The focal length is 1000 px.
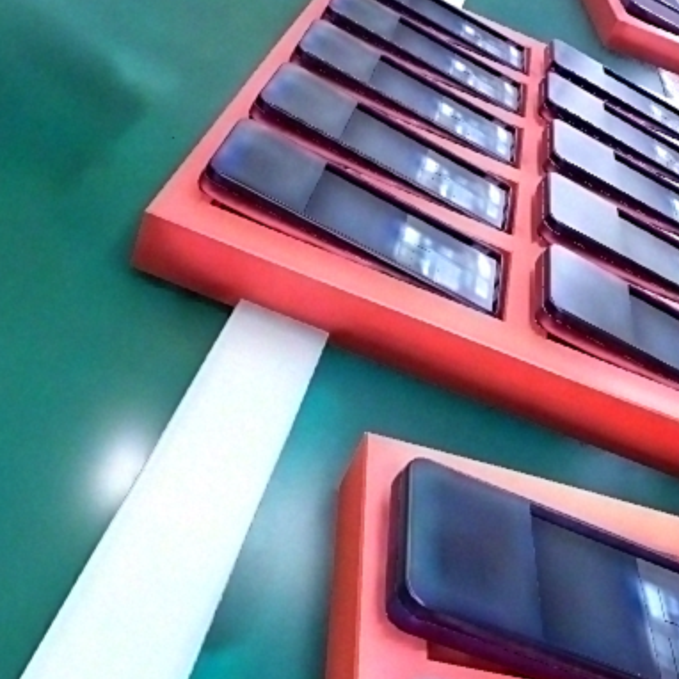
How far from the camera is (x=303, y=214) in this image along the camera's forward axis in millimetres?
377

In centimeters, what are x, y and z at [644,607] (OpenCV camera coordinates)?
(8.8, 7.7, 28.8)

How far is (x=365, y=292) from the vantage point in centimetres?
36.8

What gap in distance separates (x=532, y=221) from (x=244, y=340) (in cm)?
16.7

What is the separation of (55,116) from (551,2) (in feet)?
1.833

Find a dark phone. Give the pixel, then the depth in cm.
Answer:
(607, 589), 28.7 cm

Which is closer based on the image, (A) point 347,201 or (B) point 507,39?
(A) point 347,201

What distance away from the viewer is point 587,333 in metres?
0.379

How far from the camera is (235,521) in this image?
297 mm

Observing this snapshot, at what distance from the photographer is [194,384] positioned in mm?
335

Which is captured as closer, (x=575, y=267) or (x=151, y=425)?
(x=151, y=425)

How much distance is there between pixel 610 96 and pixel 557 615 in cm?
42.4

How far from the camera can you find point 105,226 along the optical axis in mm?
399

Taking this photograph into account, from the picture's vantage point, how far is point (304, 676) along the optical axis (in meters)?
0.272

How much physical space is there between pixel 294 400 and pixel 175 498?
62 millimetres

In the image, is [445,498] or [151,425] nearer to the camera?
[445,498]

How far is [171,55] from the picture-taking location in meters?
0.533

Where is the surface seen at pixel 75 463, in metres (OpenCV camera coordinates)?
(-0.076, 0.035, 0.306)
